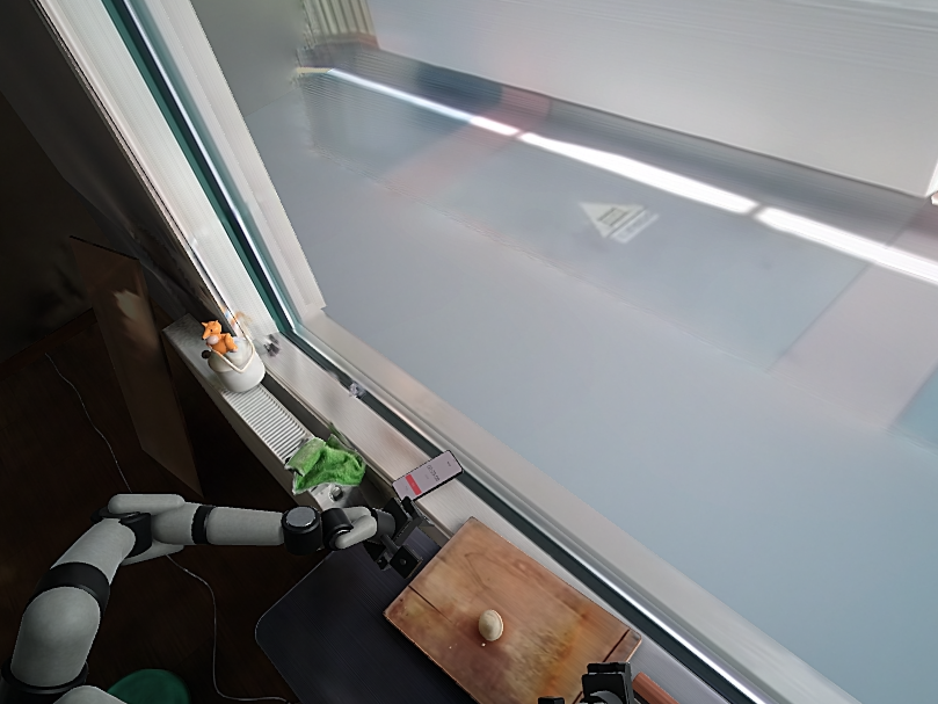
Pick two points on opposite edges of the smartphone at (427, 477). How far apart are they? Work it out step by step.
True size ≈ 15.3 cm
Edge pixels: (397, 495), (457, 460)
Size in the image = √((457 - 397)² + (495 - 460)²) = 69 px
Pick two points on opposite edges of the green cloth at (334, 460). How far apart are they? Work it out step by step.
True size ≈ 18.1 cm
Edge pixels: (285, 468), (362, 457)
Size in the image = √((362 - 285)² + (468 - 457)²) = 78 px
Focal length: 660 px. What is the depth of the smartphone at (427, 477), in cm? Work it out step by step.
Depth = focal length · true size / size in the image = 660 · 15.3 / 69 = 146.3 cm
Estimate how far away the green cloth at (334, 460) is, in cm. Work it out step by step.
Depth = focal length · true size / size in the image = 660 · 18.1 / 78 = 153.2 cm
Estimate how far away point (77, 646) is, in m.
0.789
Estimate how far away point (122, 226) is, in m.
2.460
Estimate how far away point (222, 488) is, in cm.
248.2
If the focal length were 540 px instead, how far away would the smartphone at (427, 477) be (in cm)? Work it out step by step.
Depth = focal length · true size / size in the image = 540 · 15.3 / 69 = 119.7 cm
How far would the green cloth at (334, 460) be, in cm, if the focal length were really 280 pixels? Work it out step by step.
Depth = focal length · true size / size in the image = 280 · 18.1 / 78 = 65.0 cm
